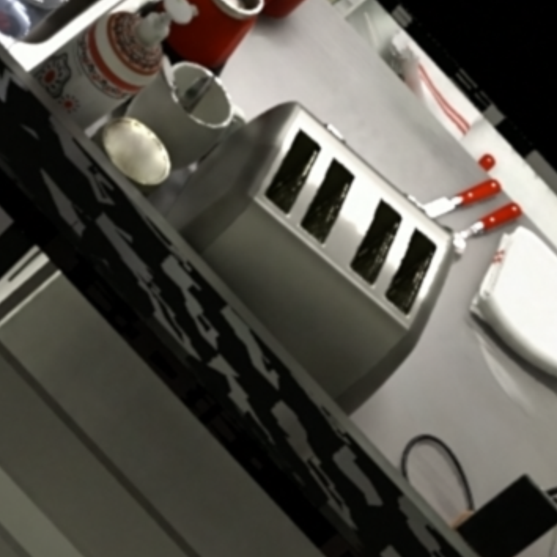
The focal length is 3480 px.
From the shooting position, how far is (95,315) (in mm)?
4264

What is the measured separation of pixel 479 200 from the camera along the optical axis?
4215mm

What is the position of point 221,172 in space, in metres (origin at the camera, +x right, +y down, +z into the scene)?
(-0.062, -0.115, 3.760)

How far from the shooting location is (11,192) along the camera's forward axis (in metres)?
3.727

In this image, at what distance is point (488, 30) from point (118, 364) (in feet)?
3.323

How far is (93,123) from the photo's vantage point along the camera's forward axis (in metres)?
3.737

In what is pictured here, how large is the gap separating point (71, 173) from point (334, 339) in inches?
12.98

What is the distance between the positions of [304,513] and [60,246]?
0.392 meters

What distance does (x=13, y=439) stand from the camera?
13.146 feet

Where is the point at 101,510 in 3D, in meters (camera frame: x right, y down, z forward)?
(-0.204, 0.267, 3.994)

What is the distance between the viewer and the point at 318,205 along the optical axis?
3824 mm

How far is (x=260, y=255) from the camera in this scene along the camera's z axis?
3667 millimetres

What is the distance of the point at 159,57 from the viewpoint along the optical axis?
12.086ft
